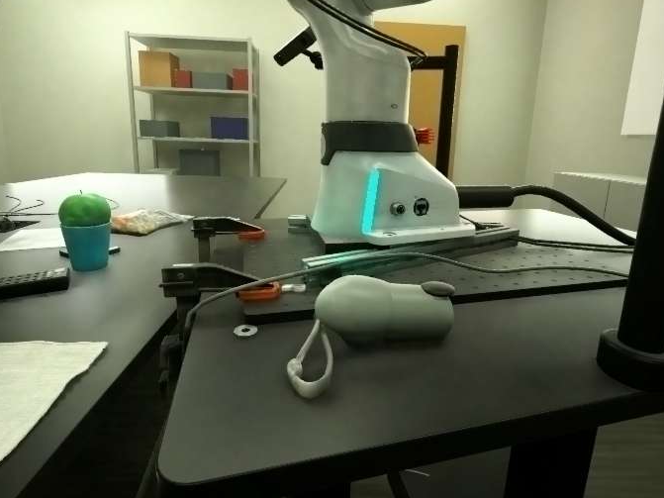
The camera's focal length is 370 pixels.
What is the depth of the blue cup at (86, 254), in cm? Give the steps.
True size ≈ 8.3 cm
Edges: (85, 226), (88, 271)
Size in the image = √((88 − 85)² + (271 − 226)²) = 45 px
Distance = focal length × true size / size in the image = 370 × 8.3 / 45 = 68.2 cm
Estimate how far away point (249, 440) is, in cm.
20.5
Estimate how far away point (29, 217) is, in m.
1.064
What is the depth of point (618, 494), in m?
1.072
